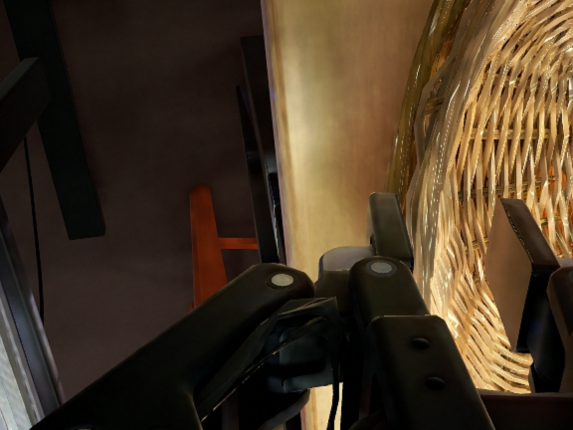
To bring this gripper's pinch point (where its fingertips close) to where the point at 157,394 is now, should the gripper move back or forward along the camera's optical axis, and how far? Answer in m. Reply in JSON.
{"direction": "back", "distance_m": 0.078}

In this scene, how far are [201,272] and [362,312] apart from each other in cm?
94.6

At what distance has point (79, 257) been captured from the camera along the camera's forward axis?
1.329 metres

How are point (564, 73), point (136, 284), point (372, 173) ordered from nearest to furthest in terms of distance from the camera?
point (564, 73) → point (372, 173) → point (136, 284)

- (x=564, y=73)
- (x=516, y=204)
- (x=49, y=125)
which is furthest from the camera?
(x=49, y=125)

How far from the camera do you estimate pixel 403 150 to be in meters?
0.171

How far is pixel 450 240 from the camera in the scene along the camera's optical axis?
0.747 feet

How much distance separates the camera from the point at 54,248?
1.315 metres

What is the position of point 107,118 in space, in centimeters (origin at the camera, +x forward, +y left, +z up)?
(121.0, 31.7, 17.1)

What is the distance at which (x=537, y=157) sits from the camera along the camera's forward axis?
0.224 meters

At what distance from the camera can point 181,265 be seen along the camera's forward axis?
135.9cm

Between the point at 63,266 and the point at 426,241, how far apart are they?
1.263 meters

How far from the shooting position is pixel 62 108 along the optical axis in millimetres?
1091

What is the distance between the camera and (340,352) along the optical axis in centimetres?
11.2

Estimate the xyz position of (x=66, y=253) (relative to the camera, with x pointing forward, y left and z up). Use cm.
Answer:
(132.2, 42.6, -7.4)

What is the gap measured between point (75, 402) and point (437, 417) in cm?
4.7

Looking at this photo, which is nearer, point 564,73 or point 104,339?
point 564,73

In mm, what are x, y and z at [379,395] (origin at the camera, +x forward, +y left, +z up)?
(103, -14, -28)

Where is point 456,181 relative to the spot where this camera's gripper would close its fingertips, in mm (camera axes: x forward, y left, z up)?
(56, -19, 15)

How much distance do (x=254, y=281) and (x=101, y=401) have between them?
37 millimetres

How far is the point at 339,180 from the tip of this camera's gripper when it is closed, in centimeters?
8.3

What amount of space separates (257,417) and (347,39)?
0.472 ft

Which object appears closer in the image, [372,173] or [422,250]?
[422,250]

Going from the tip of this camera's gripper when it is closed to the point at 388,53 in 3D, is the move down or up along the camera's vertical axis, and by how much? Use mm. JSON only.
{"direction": "up", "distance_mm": 59}

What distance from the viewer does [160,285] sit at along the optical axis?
1376 millimetres

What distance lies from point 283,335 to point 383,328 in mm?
24

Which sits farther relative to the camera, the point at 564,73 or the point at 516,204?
the point at 564,73
